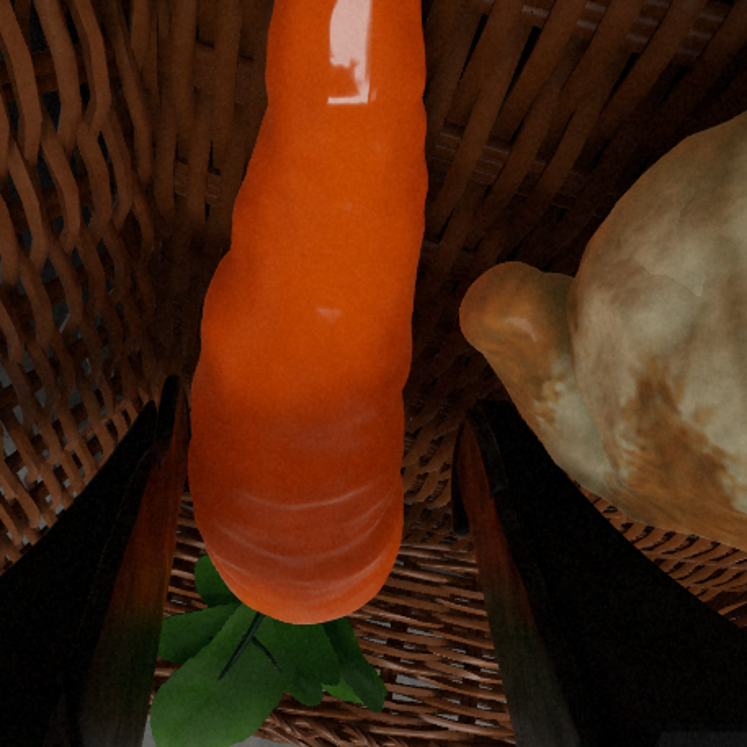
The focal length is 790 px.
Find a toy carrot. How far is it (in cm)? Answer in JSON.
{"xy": [268, 324], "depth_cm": 9.4}
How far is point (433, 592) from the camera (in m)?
0.226
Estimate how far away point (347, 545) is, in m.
0.129
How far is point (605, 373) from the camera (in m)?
0.075
